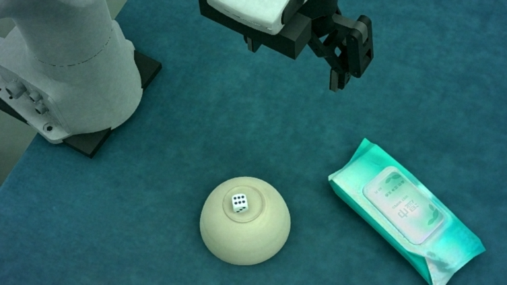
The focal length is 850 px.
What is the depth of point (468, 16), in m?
1.238
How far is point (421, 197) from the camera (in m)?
1.046
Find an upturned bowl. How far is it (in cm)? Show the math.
Pixel: (218, 225)
Endpoints: (200, 221), (290, 221)
Apparent size = 290 - 200 = 90 px
Real size ≈ 11.3 cm
Depth = focal length * real size / apparent size = 850 * 11.3 / 90 = 106.7 cm
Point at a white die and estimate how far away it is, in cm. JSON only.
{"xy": [238, 204], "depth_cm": 102.2}
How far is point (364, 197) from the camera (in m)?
1.053
